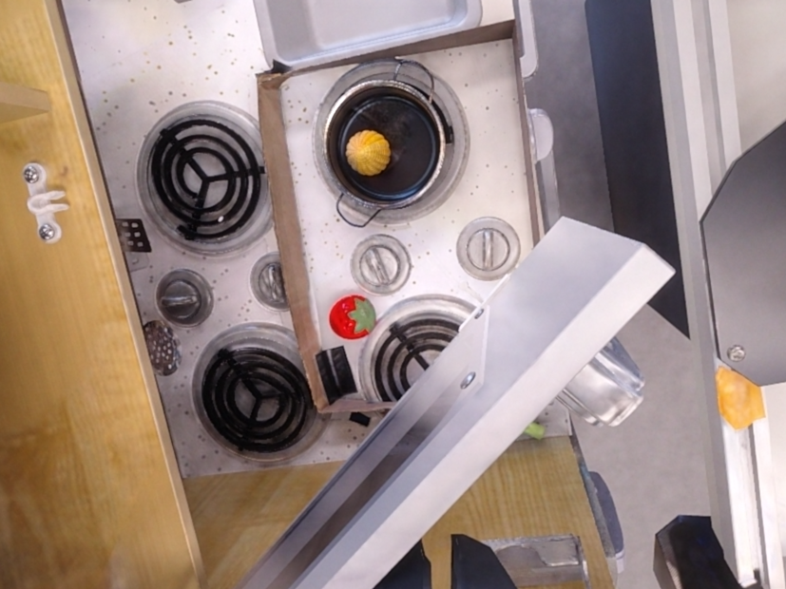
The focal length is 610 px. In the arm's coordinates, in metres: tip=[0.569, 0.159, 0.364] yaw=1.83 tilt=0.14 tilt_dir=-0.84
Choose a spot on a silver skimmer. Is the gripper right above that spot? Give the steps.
Silver skimmer: at (165, 331)
Where the gripper would land: (477, 314)
Gap right in the picture: about -0.255 m
Gap up in the picture: about -0.009 m
Picture right, in the arm's axes = (cos(yaw), sin(yaw)) = (cos(1.83), sin(1.83)) = (-0.256, 0.967)
Picture up, in the arm's axes = (-sin(yaw), cos(yaw)) = (-0.967, -0.256)
Move = gap right * picture right + gap up * picture up = -0.255 * (-0.256, 0.967) + (-0.009) * (-0.967, -0.256) = (0.074, -0.244) m
New position = tip + move = (0.569, 0.159) + (0.074, -0.244) = (0.643, -0.085) m
Length of the move = sqrt(0.074^2 + (-0.244)^2) = 0.255 m
Lined up (within 0.02 m)? 0.255 >= 0.02, so no
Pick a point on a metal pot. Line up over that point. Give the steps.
Metal pot: at (363, 109)
Where the gripper would land: (477, 314)
Gap right in the picture: about -0.097 m
Gap up in the picture: about 0.170 m
Picture right, in the arm's axes = (cos(yaw), sin(yaw)) = (cos(1.83), sin(1.83)) = (-0.256, 0.967)
Picture up, in the arm's axes = (-sin(yaw), cos(yaw)) = (-0.967, -0.256)
Move = gap right * picture right + gap up * picture up = -0.097 * (-0.256, 0.967) + 0.170 * (-0.967, -0.256) = (-0.140, -0.137) m
New position = tip + move = (0.569, 0.159) + (-0.140, -0.137) = (0.429, 0.022) m
Length of the move = sqrt((-0.140)^2 + (-0.137)^2) = 0.196 m
Already lined up (within 0.02 m)? 0.196 >= 0.02, so no
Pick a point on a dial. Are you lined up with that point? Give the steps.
Dial: at (481, 252)
Where the gripper would land: (477, 314)
Gap right in the picture: about 0.002 m
Gap up in the picture: about 0.054 m
Picture right, in the arm's axes = (cos(yaw), sin(yaw)) = (cos(1.83), sin(1.83)) = (-0.256, 0.967)
Picture up, in the arm's axes = (-sin(yaw), cos(yaw)) = (-0.967, -0.256)
Move = gap right * picture right + gap up * picture up = 0.002 * (-0.256, 0.967) + 0.054 * (-0.967, -0.256) = (-0.053, -0.012) m
New position = tip + move = (0.569, 0.159) + (-0.053, -0.012) = (0.516, 0.147) m
Length of the move = sqrt((-0.053)^2 + (-0.012)^2) = 0.054 m
Lined up (within 0.02 m)? 0.054 >= 0.02, so no
